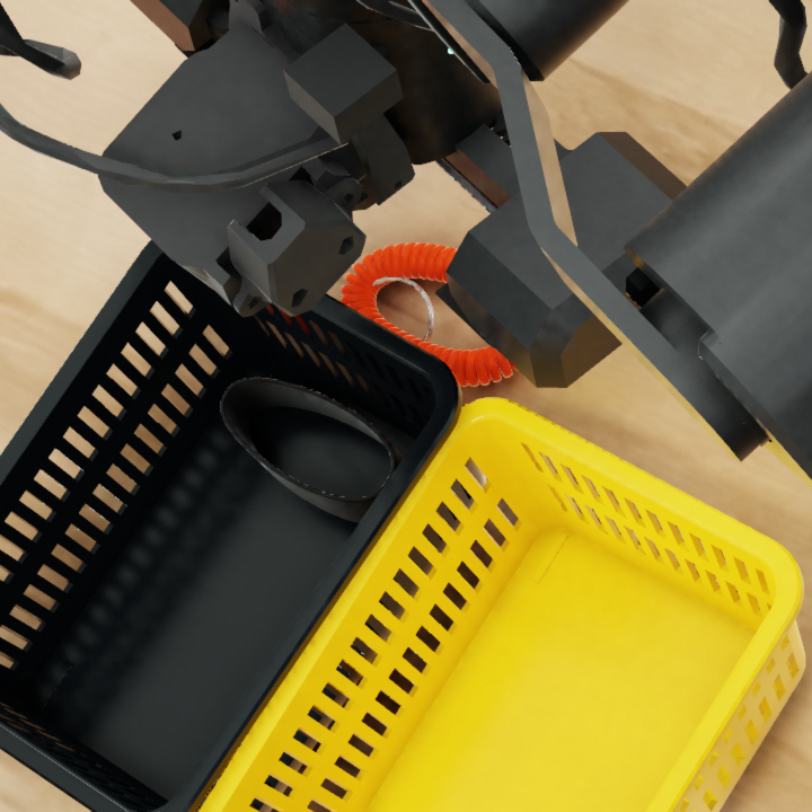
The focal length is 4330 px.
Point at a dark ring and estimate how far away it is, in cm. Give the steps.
Pixel: (235, 408)
Edge pixels: (277, 479), (332, 398)
Apparent span = √((332 − 277)² + (479 − 398)²) = 98 px
Physical span ≈ 2.8 cm
Distance from the camera = focal length × physical span / apparent span = 4330 × 2.8 / 98 = 123.7 cm
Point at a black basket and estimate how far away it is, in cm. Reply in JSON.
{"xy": [181, 654], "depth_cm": 122.9}
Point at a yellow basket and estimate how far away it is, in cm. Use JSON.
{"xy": [519, 702], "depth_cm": 119.0}
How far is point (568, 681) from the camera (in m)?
1.187
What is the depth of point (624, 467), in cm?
113.8
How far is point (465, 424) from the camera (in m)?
1.159
